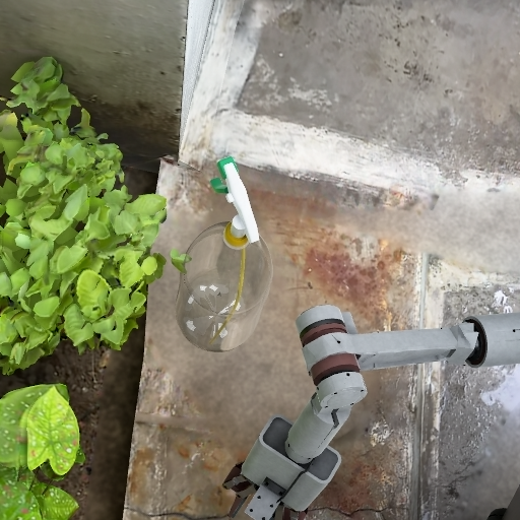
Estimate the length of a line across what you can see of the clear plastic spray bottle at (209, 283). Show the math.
Physical size ≈ 11.4 cm
Edge pixels: (179, 274), (265, 300)
Size in the image = √((265 - 179)² + (300 - 274)²) = 90 px
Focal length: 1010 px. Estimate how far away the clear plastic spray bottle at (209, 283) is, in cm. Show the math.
Distance from the camera = focal length · physical size / size in the image = 1010 · 11.4 / 90 = 127.9 cm
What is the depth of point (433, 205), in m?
1.582
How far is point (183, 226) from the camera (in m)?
1.524
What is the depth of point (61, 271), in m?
1.193
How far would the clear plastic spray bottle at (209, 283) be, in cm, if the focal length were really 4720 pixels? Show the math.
Distance from the camera = focal length · physical size / size in the image = 4720 · 11.4 / 90 = 597.9 cm
